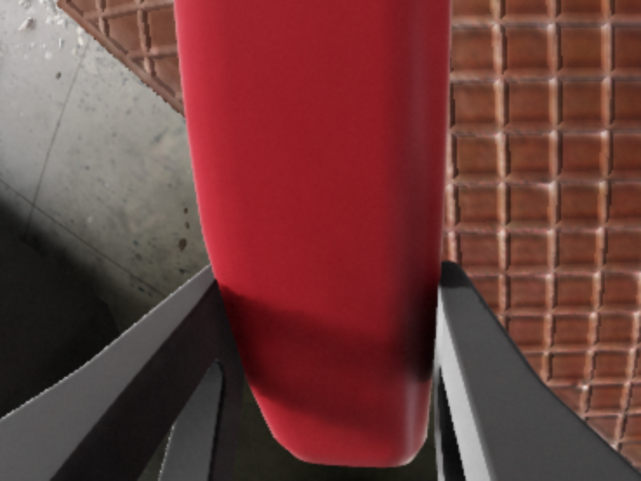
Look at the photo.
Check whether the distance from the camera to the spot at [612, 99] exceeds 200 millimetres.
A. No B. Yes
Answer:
A. No
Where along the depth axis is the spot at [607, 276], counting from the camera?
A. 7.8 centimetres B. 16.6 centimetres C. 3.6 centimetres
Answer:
B. 16.6 centimetres
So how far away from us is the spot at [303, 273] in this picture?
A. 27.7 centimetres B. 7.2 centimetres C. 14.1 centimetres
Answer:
B. 7.2 centimetres
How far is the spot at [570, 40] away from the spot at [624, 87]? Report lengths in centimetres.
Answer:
2.0 centimetres
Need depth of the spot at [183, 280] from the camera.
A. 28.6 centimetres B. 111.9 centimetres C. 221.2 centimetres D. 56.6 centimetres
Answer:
D. 56.6 centimetres
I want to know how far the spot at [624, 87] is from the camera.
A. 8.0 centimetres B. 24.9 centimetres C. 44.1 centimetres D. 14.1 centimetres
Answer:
D. 14.1 centimetres
